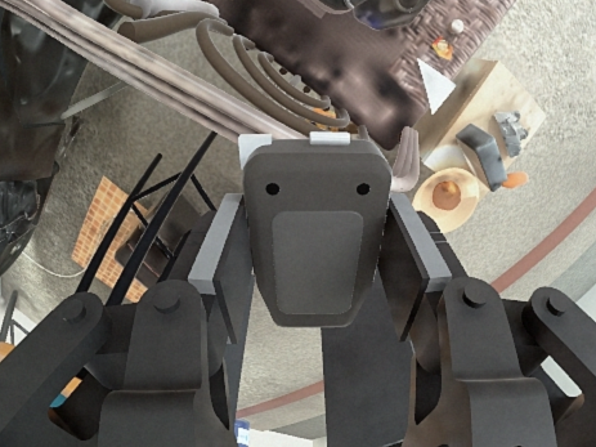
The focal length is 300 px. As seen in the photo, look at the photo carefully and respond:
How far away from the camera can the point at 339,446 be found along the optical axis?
279 millimetres

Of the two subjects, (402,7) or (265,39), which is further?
(265,39)

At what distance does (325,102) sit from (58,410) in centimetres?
42.5

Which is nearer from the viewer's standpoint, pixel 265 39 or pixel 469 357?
pixel 469 357

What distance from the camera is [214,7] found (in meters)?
0.353

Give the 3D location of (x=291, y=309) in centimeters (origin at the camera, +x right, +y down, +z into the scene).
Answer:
(-0.2, 2.9, 9.5)

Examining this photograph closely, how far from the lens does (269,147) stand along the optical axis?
0.237 ft

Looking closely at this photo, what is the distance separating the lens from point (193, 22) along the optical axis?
27.1 cm

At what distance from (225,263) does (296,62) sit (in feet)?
1.460

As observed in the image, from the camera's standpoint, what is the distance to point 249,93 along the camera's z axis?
0.272m

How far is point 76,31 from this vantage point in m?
0.159

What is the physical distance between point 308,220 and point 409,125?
473 mm

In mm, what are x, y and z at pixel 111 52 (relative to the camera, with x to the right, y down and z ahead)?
(-162, -141, 187)

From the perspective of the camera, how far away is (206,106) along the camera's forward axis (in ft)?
0.752

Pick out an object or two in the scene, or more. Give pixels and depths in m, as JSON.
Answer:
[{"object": "grey angular block", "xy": [482, 155], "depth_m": 0.536}, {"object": "dark grey gadget", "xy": [291, 196], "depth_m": 0.072}, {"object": "white paper", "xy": [437, 90], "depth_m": 0.426}]

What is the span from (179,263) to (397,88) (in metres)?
0.478

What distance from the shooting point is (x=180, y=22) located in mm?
249

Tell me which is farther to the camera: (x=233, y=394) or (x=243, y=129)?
(x=233, y=394)
